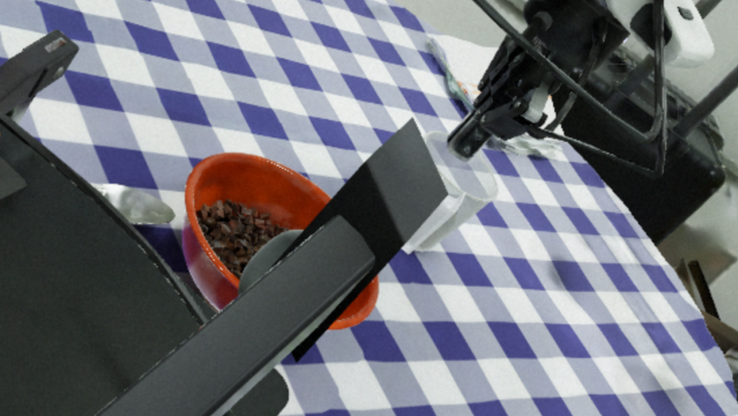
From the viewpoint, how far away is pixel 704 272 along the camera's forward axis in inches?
97.54

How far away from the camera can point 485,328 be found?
958mm

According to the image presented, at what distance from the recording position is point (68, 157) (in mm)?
777

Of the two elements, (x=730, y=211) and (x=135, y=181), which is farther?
(x=730, y=211)

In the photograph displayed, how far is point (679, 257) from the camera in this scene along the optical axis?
2470 mm

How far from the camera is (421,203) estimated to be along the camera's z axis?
0.345m

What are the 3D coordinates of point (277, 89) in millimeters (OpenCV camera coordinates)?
(-88, -113, 1025)

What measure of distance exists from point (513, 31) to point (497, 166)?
0.542 metres

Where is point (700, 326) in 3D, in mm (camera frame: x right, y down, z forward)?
(379, 135, 1233)

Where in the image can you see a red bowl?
(286, 193)

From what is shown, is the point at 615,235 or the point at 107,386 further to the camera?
the point at 615,235

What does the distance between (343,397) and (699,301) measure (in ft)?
6.274

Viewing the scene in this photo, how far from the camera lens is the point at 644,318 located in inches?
45.86

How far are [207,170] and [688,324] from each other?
2.213 ft

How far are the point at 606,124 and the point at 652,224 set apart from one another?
9.34 inches

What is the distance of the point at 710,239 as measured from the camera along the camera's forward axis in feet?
7.984

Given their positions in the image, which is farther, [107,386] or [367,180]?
[107,386]

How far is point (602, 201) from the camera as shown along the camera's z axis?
131.4cm
